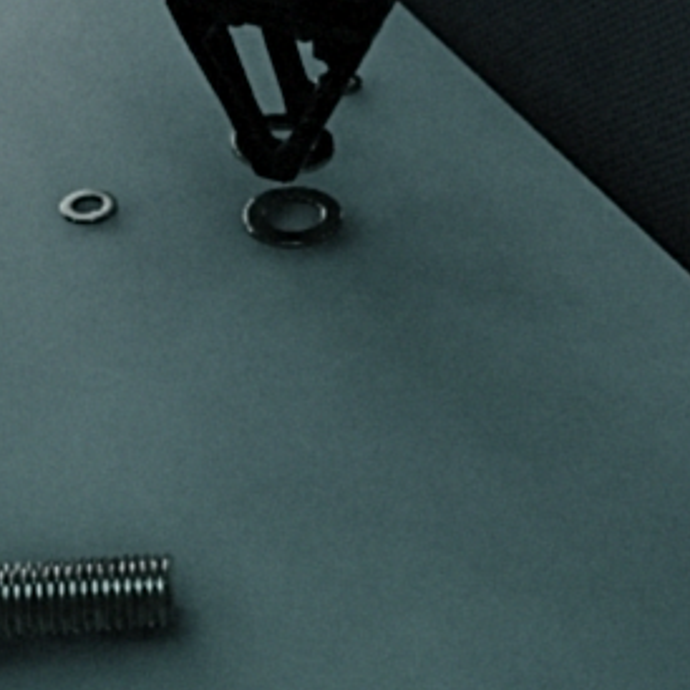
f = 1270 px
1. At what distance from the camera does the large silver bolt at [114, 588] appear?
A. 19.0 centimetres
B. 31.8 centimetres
B.
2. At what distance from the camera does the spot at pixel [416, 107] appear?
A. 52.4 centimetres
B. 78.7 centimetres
A.
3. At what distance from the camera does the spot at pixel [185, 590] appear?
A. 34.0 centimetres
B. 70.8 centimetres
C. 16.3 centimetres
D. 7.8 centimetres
A.
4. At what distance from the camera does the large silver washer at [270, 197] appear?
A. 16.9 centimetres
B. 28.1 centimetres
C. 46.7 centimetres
C.
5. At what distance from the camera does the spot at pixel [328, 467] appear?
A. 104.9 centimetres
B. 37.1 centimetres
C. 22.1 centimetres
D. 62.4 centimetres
B.
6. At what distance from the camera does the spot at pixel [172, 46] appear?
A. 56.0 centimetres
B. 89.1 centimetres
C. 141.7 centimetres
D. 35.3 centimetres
A.
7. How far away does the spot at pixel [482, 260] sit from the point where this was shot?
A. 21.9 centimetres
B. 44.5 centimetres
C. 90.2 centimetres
B.
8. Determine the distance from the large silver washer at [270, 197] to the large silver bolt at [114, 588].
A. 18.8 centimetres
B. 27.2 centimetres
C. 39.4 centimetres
A.
